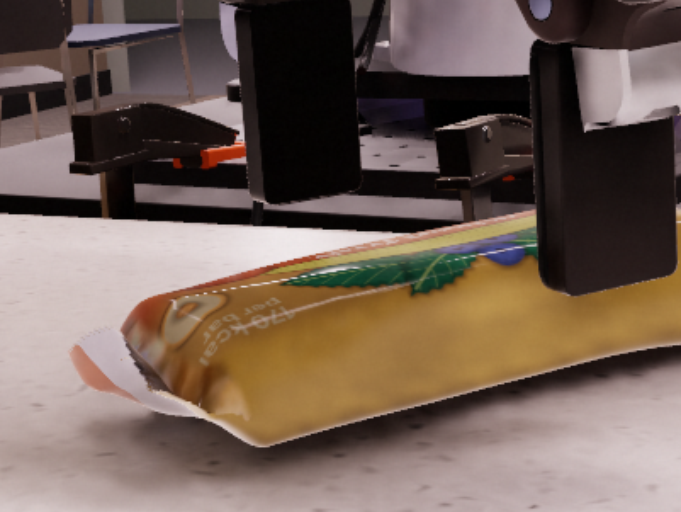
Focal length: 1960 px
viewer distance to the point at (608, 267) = 29.1 cm.
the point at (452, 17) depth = 97.2 cm.
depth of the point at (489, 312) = 31.3 cm.
